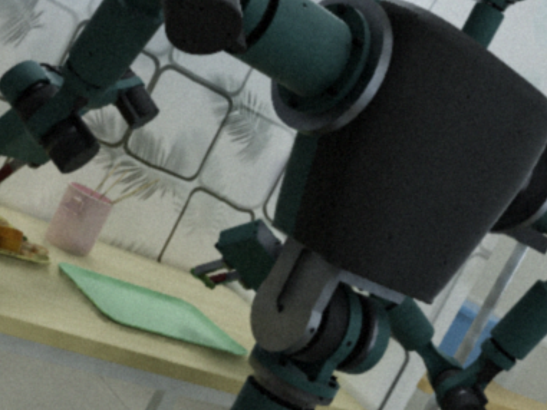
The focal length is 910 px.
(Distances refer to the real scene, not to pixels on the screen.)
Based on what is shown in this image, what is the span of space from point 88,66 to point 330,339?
1.421 feet

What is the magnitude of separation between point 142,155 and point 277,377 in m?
0.856

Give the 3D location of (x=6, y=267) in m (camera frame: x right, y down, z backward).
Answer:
(-0.402, 0.094, -1.373)

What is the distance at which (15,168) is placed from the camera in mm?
1515

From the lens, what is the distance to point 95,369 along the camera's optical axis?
130.3 centimetres

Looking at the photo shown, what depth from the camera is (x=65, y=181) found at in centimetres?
180.0

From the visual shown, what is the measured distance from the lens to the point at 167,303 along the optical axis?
165.0 cm

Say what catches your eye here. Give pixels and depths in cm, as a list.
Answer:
- pink bucket [75,237]: 163.1 cm
- green tray [141,310]: 151.3 cm

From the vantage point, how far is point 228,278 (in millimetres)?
1517

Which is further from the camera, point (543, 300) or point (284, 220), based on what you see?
point (543, 300)

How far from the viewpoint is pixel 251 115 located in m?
1.982

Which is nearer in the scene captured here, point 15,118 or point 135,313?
point 15,118

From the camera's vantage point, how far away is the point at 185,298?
5.811ft

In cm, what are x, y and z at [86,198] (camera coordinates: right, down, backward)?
(-33.1, -1.1, -162.3)

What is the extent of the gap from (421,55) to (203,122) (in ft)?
3.180

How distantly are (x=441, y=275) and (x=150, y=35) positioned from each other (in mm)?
465

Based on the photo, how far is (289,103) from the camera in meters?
1.021

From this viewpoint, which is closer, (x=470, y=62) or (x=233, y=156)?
(x=470, y=62)
